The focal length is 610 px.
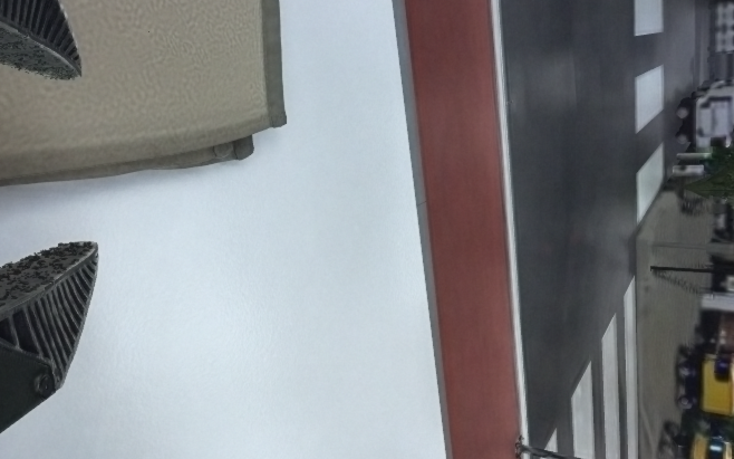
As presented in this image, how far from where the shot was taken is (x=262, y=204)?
1.215 feet

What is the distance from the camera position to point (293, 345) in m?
0.401

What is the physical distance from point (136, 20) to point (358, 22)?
219mm

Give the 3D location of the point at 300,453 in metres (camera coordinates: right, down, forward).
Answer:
(-0.045, 0.151, 0.412)

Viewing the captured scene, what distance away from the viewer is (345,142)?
440 millimetres

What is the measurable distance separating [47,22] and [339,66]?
29.2cm

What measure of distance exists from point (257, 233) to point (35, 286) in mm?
223

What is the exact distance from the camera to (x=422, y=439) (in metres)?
0.561

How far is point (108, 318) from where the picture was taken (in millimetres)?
285

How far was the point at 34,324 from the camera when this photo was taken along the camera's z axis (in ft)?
0.463

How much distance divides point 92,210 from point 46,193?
2.2cm

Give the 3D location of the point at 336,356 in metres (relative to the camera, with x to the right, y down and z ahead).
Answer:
(-0.022, 0.092, 0.442)

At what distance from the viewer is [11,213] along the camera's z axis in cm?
24.6

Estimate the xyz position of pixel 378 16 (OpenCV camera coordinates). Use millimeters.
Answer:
(9, -165, 471)

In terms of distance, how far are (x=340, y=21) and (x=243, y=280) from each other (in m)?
0.198

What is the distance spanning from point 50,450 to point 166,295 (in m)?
0.086

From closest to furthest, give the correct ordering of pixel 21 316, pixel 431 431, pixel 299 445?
1. pixel 21 316
2. pixel 299 445
3. pixel 431 431

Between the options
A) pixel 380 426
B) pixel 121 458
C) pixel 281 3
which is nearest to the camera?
pixel 121 458

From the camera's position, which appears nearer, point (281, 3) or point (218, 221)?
point (218, 221)

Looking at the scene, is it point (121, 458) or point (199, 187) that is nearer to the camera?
point (121, 458)

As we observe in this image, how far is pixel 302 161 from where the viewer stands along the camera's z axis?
0.401m

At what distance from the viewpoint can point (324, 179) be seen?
16.57 inches

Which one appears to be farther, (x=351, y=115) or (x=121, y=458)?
(x=351, y=115)
